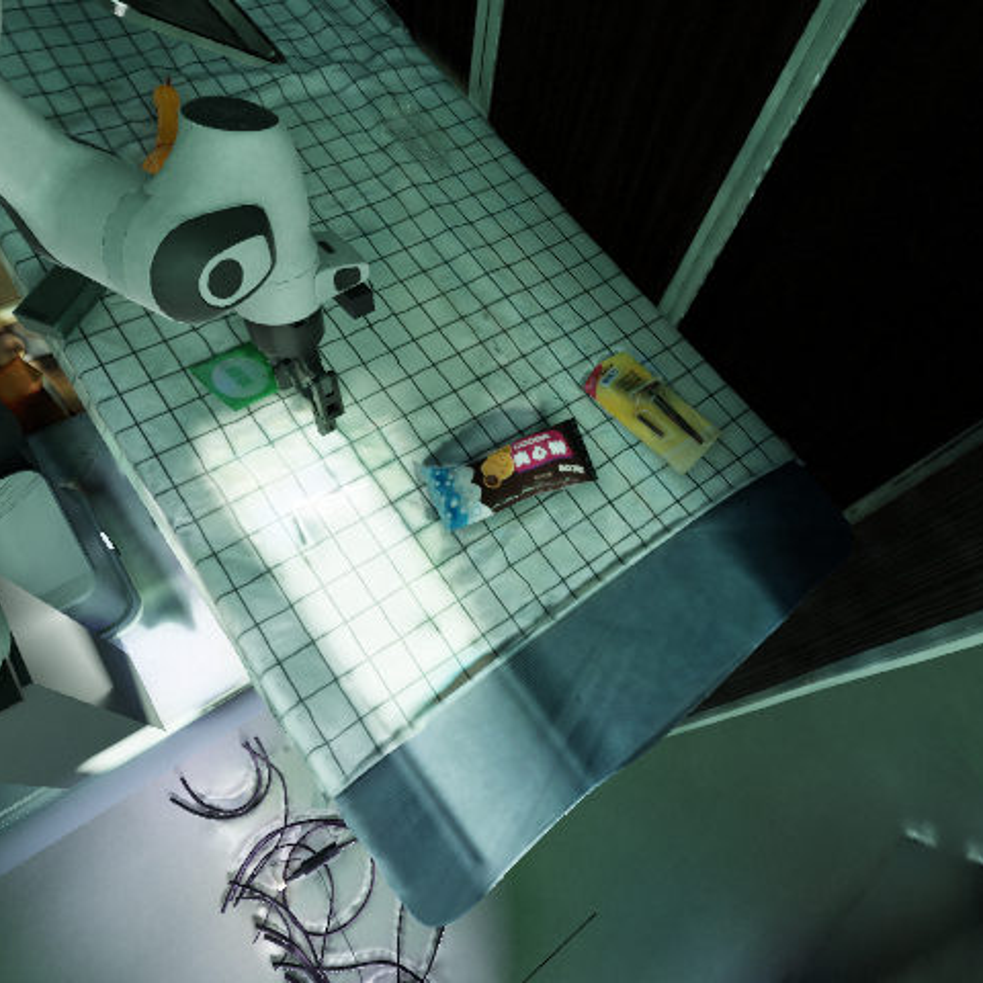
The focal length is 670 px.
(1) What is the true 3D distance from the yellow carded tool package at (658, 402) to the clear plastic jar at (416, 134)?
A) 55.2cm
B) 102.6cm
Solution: A) 55.2cm
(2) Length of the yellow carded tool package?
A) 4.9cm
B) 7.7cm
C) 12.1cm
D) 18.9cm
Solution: D) 18.9cm
